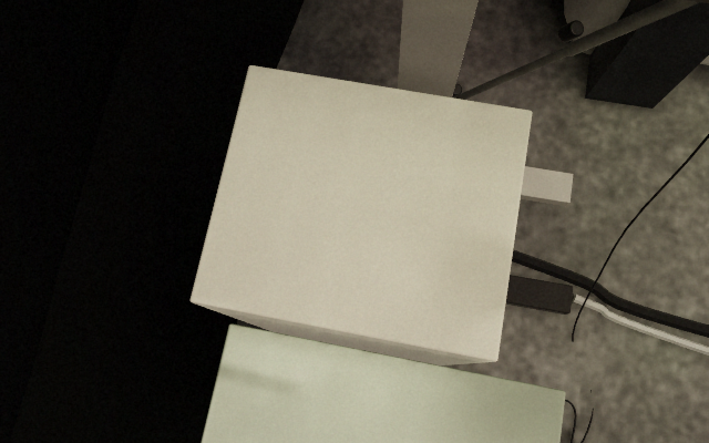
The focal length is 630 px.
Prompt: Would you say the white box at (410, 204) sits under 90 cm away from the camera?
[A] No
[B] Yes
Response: B

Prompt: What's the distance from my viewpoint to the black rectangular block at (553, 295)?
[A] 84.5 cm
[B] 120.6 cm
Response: B

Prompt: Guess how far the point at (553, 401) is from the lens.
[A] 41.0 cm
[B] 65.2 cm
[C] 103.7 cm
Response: B

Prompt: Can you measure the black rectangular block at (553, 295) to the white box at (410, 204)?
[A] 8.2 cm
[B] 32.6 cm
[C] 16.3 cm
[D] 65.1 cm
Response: D

